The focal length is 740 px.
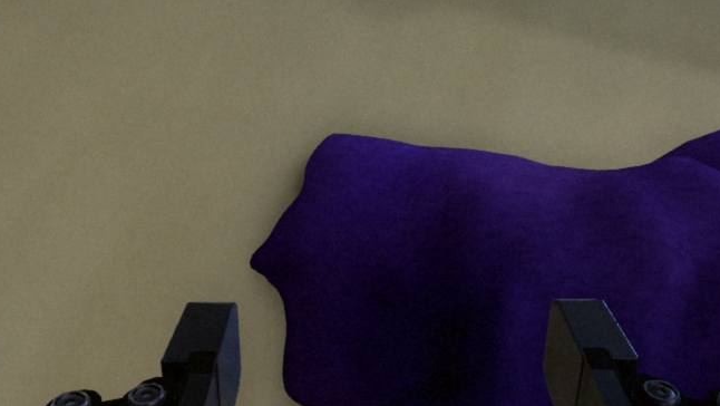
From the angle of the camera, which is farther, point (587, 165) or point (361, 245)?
point (587, 165)

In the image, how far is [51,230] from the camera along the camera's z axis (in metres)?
0.215

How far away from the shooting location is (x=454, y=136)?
0.242 meters

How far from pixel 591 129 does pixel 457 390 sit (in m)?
0.115

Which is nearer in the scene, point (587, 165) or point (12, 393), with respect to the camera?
point (12, 393)

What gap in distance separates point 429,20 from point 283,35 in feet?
0.186

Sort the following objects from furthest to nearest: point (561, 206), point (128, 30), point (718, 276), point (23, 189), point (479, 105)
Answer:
point (128, 30)
point (479, 105)
point (23, 189)
point (561, 206)
point (718, 276)

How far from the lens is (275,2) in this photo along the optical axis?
11.68 inches

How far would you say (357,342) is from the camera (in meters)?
0.174

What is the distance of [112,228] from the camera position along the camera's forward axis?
0.216 meters

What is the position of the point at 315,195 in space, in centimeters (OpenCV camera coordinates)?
(-1.2, -0.2, 20.7)

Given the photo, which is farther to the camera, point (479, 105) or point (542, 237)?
point (479, 105)

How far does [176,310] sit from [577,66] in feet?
0.540

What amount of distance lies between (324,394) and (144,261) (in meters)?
0.068

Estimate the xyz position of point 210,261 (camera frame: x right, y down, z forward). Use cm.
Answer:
(-4.2, 1.6, 20.7)

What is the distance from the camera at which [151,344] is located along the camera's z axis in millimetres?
189

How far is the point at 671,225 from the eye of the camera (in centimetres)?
16.4

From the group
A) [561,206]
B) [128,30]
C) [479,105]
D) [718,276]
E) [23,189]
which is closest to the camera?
[718,276]

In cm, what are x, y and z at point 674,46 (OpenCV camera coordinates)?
(11.6, -5.8, 27.5)

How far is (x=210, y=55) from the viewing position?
273mm

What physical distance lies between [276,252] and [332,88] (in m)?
0.080

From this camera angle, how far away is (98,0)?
0.298 metres

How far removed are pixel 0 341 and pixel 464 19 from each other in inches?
7.71
